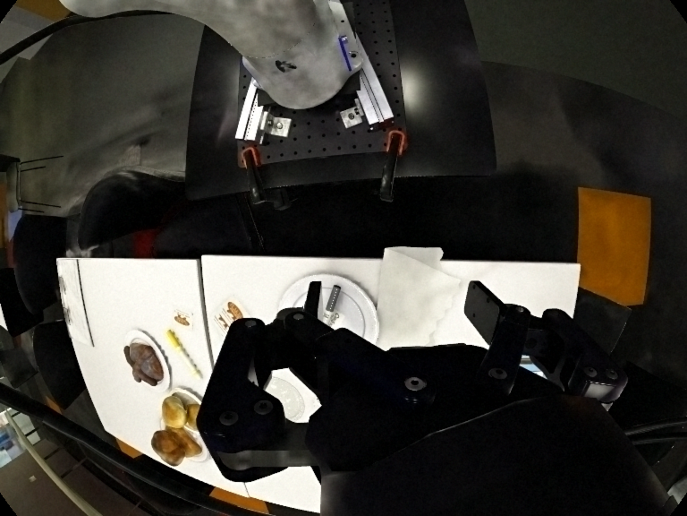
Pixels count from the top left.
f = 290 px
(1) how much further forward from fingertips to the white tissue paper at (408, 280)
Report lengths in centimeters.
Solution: around 28.1 cm
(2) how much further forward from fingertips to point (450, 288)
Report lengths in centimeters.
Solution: around 26.5 cm
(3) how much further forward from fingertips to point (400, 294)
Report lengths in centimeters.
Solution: around 27.9 cm
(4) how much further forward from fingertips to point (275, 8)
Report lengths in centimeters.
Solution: around 9.7 cm
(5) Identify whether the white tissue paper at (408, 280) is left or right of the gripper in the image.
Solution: right
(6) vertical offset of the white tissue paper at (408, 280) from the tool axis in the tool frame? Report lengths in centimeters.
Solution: down by 11.6 cm
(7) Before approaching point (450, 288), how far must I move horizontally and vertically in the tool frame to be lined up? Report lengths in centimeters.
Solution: right by 15.6 cm; down by 12.6 cm
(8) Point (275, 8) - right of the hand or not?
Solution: no
